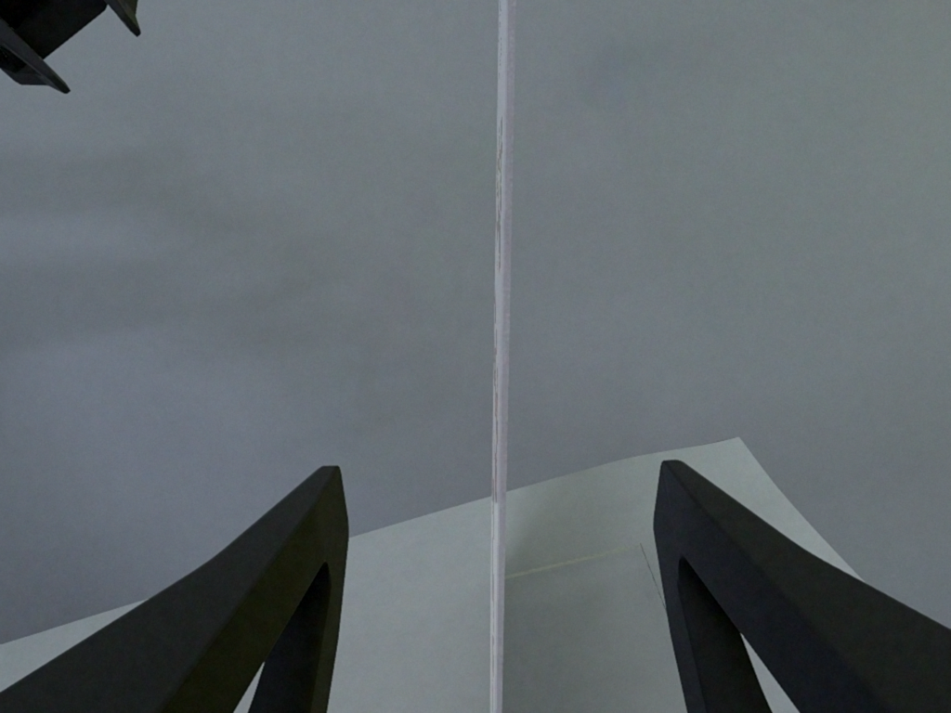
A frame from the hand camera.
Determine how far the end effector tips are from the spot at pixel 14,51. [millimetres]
392 mm from the fingertips.
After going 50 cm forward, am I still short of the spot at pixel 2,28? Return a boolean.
False
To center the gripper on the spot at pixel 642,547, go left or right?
Hmm, right.
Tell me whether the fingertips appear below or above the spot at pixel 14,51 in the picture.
The fingertips appear below the spot at pixel 14,51 in the picture.
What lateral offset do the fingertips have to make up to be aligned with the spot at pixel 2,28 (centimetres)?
Close to 24.4 cm to the left.
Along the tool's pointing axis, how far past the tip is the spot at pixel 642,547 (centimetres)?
About 16.8 cm along the axis.
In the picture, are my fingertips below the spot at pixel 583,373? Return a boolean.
True.
